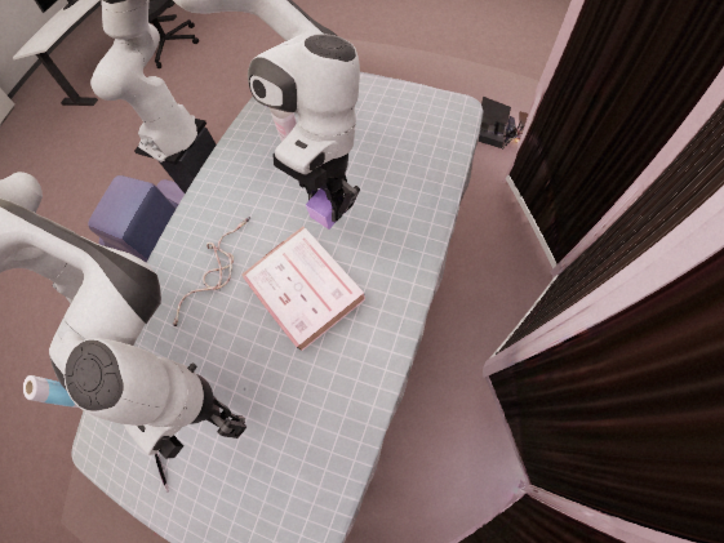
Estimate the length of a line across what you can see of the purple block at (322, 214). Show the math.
Physical size ~ 7.3 cm
Edges: (313, 196), (330, 229)
Size in the image = sqrt((330 - 313)**2 + (229 - 196)**2) = 37 px
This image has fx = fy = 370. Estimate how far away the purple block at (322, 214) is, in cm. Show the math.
Depth = focal length * physical size / size in the image = 370 * 7.3 / 37 = 73.0 cm
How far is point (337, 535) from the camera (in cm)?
61.1
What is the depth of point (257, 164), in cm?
94.8
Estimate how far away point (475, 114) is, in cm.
97.0
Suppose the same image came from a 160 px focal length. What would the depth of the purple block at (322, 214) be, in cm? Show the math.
Depth = focal length * physical size / size in the image = 160 * 7.3 / 37 = 31.6 cm
